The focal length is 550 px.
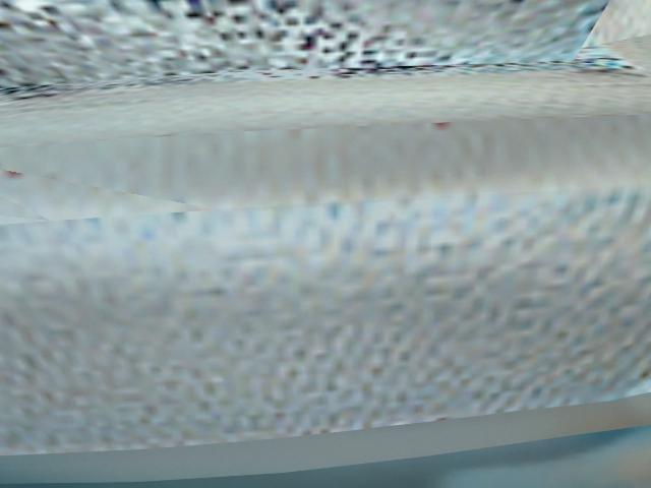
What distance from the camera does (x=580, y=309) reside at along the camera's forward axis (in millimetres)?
24

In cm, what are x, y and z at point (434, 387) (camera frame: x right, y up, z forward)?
(0.5, -0.7, 2.6)

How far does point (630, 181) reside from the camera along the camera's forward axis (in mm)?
21

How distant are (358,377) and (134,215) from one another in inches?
0.49

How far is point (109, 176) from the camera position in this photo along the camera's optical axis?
0.020m

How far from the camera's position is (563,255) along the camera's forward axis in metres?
0.022

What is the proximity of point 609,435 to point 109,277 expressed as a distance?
24 mm

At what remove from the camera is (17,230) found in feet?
0.063

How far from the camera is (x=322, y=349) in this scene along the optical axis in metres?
0.024

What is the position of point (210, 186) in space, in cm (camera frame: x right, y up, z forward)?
(-0.4, 0.2, 2.0)

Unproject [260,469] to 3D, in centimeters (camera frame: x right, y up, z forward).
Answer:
(-0.3, -1.1, 2.6)

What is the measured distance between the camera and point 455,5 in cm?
2.5

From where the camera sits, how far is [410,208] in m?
0.020

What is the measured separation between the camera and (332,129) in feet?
0.067

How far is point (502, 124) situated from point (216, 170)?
11 mm
